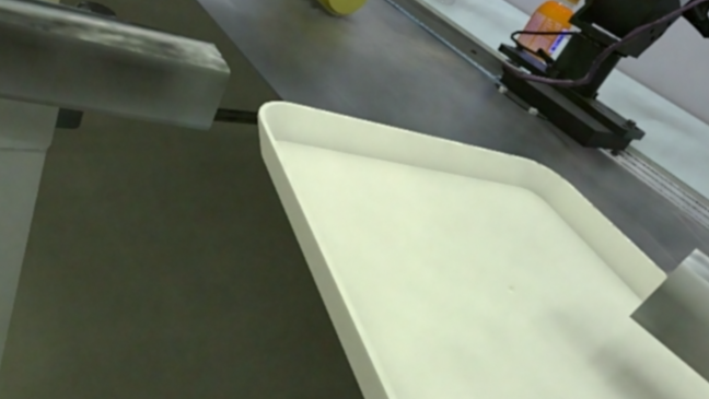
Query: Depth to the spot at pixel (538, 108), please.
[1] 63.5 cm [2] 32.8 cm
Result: 1
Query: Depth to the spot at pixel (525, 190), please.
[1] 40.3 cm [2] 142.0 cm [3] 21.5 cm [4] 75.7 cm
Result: 1
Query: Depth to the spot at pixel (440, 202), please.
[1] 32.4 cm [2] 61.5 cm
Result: 1
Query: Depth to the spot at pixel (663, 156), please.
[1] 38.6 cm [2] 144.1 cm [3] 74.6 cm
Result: 3
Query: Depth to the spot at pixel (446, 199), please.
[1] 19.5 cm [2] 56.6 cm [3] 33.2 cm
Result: 3
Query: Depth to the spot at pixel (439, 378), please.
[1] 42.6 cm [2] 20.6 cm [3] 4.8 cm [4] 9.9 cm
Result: 2
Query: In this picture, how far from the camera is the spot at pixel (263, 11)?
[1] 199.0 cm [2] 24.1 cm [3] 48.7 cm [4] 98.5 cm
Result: 3
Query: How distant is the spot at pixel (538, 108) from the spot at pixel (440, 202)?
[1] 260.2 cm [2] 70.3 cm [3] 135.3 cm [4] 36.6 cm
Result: 4
